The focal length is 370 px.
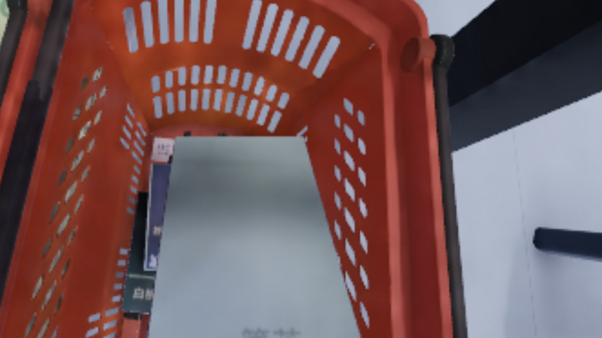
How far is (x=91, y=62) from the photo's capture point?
30.0cm

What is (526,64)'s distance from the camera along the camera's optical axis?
45.8cm

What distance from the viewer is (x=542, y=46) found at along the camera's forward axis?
0.442m

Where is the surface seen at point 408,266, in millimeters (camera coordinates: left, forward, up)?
(-72, 299, -72)

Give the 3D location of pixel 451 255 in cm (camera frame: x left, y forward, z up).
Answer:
(-9.4, 27.8, -5.8)

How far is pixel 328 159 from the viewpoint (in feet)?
1.342

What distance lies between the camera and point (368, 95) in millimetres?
355

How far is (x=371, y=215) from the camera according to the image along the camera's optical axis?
32.2 centimetres

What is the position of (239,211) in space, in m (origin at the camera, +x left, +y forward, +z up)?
(0.029, 0.154, -0.018)

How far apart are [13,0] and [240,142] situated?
209 millimetres

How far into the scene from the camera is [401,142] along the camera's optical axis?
327 mm

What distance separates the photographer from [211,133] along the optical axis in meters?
0.536

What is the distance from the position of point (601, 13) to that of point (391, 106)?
209 mm

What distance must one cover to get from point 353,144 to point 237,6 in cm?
17.6

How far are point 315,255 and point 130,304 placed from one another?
37.1 centimetres

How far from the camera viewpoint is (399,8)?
338 mm
